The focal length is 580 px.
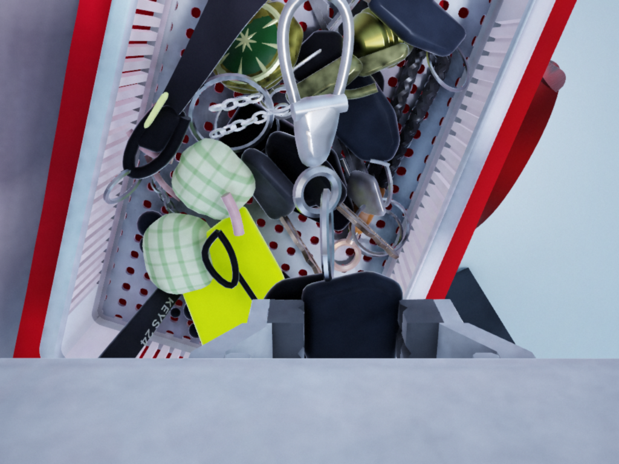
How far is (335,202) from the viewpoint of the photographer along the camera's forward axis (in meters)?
0.161

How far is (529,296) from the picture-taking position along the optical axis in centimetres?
92.9

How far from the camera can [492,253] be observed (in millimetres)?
910

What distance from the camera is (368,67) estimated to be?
0.745 ft

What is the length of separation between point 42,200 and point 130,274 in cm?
7.6

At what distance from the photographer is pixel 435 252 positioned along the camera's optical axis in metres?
0.236

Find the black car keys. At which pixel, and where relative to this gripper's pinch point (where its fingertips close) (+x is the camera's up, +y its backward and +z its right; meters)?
(341, 325), offset (0.000, 0.007, -0.003)

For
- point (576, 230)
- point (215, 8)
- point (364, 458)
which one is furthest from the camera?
point (576, 230)

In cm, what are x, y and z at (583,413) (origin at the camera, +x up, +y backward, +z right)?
(-3.0, -9.6, 4.6)

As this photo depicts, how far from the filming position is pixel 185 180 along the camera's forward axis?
9.19 inches

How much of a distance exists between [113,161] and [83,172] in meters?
0.020

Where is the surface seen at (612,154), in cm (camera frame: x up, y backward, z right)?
(11.5, -85.5, 44.7)

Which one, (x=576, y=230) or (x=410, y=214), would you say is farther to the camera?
(x=576, y=230)

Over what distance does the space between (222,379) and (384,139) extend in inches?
6.39

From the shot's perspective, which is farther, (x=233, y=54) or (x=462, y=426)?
(x=233, y=54)

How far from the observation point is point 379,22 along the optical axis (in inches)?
8.99

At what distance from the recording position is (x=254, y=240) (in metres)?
0.247

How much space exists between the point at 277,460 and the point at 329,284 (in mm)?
76

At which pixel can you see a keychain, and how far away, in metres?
(204, 280), 0.249 metres
